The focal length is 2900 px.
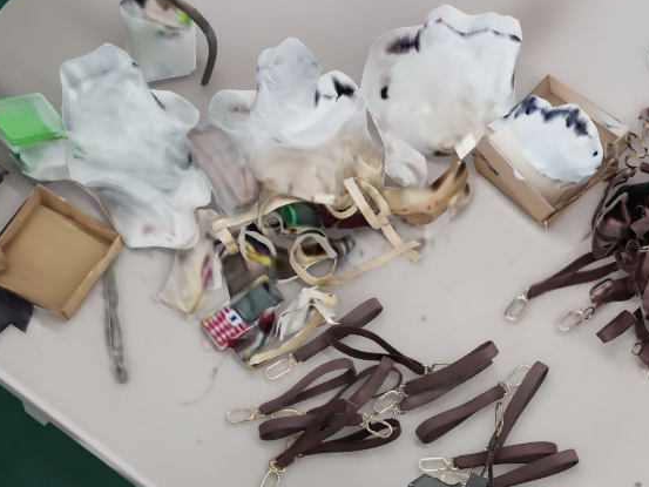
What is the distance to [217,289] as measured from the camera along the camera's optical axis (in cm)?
442.5

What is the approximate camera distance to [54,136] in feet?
14.50

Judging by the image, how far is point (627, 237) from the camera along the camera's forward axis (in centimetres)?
440.6

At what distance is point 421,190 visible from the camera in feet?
14.50

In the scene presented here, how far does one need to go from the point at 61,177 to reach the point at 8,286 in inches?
7.38

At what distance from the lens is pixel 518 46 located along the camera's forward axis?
438.2cm

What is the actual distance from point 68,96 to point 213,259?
0.34 meters

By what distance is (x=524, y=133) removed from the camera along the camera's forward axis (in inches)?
173.41

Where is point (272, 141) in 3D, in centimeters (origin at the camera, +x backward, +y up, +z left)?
(-435.6, 15.3, 7.8)

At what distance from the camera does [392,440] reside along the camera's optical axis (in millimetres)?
4298

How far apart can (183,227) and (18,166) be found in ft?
0.93

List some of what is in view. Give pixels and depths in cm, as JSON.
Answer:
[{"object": "large plastic bag", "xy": [120, 134], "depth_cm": 435.7}, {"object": "green box", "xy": [20, 119], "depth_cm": 440.7}, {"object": "brown loop strap", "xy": [492, 482], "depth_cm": 424.4}]

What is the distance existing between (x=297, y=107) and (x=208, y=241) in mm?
294

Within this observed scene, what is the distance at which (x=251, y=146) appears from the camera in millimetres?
4386

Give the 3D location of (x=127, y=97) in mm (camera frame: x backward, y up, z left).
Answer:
(-4333, 217, 294)
